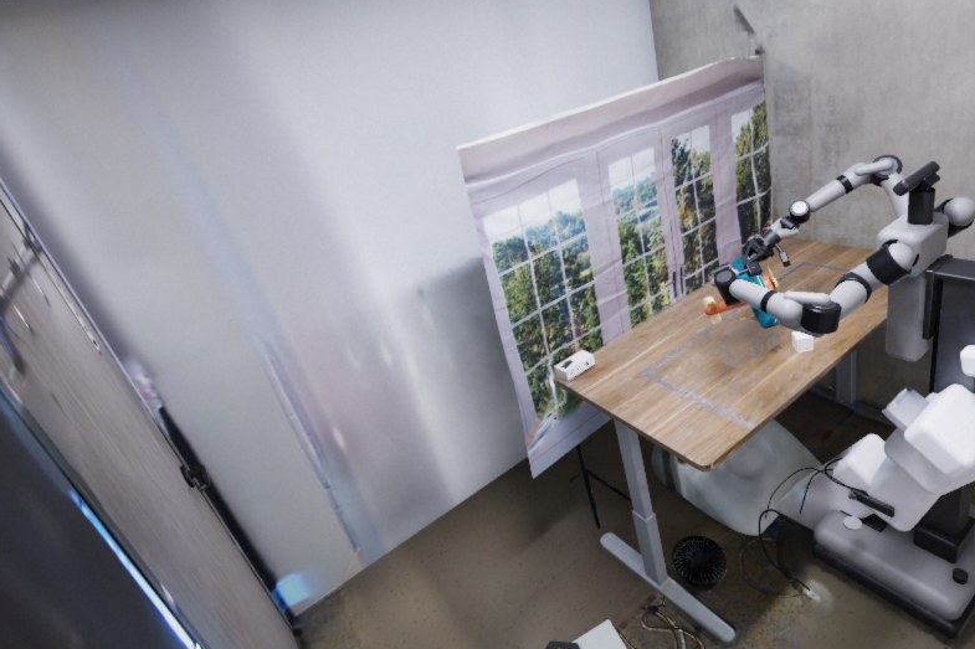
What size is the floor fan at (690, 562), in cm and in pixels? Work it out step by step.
Actual span ≈ 20.9 cm
Endpoints: (671, 562), (726, 562)
Span in the image = 726 - 671 = 55 px
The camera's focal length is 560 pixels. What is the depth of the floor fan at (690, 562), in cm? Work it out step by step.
Depth = focal length × actual span / span in the image = 560 × 20.9 / 55 = 212.8 cm
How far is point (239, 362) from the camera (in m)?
2.109
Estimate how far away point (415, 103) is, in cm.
227.9
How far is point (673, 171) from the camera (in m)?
2.236
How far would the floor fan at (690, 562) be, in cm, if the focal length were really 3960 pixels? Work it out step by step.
Depth = focal length × actual span / span in the image = 3960 × 20.9 / 55 = 1504.8 cm
